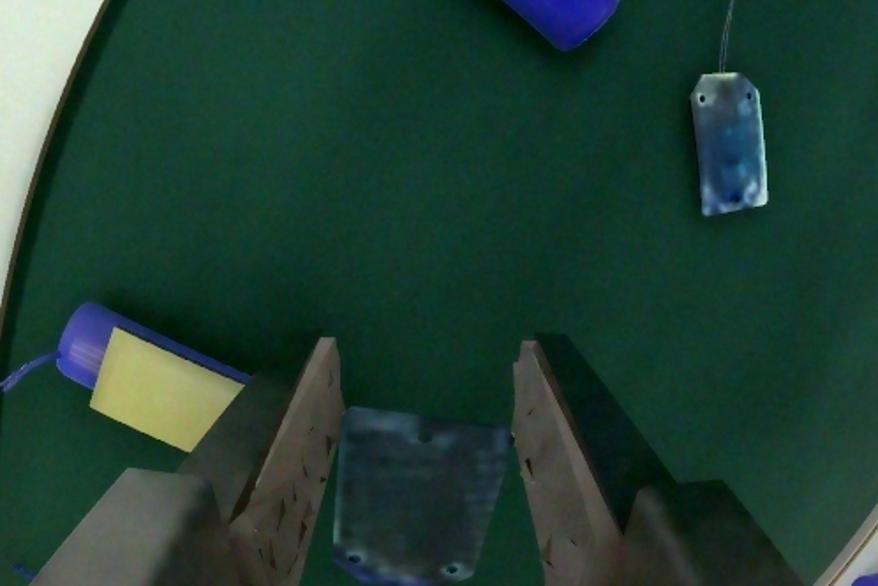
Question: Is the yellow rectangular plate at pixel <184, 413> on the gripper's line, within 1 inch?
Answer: no

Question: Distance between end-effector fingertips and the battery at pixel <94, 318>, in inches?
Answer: 3.1

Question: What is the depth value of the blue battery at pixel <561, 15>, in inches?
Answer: 3.4

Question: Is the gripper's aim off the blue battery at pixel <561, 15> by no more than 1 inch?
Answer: no

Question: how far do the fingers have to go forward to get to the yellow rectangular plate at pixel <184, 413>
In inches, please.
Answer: 0.7

